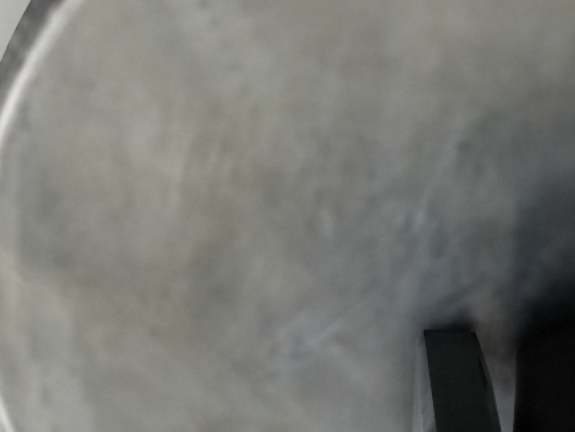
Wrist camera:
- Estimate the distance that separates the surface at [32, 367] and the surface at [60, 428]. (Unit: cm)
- about 1.1 centimeters
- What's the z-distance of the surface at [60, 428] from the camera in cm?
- about 18.0 centimeters
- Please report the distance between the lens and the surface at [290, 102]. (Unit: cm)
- about 15.0 centimeters
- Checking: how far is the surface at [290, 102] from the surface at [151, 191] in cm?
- about 2.0 centimeters
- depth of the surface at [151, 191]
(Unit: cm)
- about 15.8 centimeters
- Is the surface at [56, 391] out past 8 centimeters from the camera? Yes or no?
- yes
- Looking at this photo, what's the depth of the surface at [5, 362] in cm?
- about 17.5 centimeters
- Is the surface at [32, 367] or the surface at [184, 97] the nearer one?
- the surface at [184, 97]
